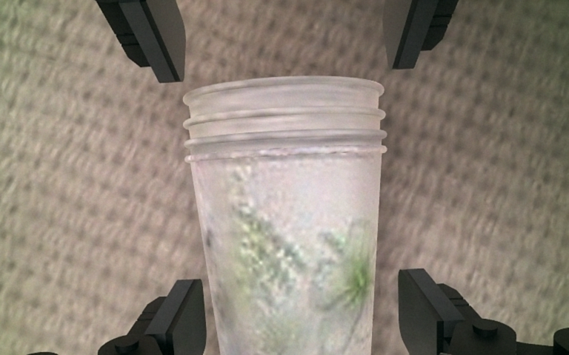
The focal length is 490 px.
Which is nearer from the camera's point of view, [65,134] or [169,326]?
[169,326]

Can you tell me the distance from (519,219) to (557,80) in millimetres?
63

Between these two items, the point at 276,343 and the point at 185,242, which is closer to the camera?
the point at 276,343

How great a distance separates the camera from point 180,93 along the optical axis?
0.217m

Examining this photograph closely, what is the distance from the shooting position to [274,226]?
0.146m

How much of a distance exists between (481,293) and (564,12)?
0.424 feet

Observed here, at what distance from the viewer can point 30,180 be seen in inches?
8.46

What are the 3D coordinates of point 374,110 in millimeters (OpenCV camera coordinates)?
(28, -21, 155)

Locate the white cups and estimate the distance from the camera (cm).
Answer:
(315, 198), 14.6 cm

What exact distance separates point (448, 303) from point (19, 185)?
0.184 metres

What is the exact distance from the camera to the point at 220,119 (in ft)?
0.484

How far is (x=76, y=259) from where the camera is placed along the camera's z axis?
0.211m

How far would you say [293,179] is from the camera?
14.4 centimetres

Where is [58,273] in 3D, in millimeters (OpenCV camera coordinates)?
(-97, 41, 210)

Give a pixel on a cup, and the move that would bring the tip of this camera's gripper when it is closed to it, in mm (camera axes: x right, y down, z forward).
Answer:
[335,137], offset (10, -51, -2)

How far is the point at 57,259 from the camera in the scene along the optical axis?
211mm

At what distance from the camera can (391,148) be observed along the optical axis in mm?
213

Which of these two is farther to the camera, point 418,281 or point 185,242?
point 185,242

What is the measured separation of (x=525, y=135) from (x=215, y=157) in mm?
141
